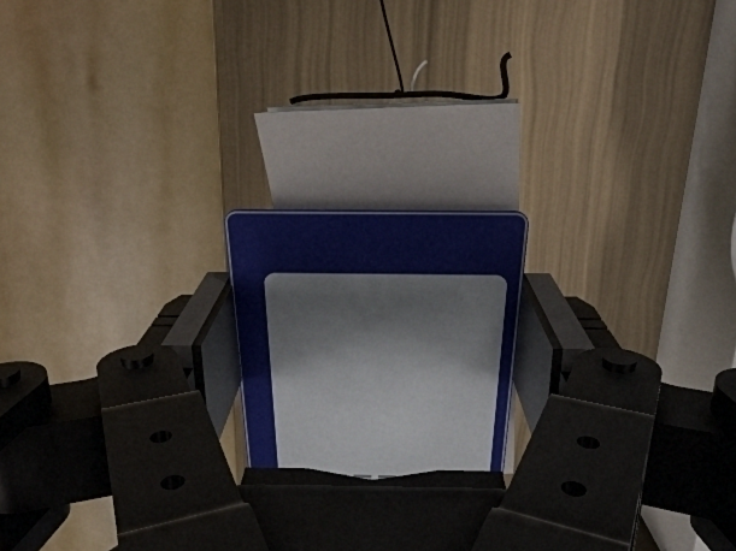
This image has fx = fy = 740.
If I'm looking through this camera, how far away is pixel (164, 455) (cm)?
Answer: 8.1 centimeters.
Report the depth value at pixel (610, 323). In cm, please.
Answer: 32.1 centimeters.
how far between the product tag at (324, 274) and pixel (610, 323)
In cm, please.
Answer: 21.2 centimeters.
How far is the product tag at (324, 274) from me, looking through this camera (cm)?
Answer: 14.2 centimeters.
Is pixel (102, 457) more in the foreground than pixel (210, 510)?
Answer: No.
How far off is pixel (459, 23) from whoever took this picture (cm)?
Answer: 27.7 centimeters.
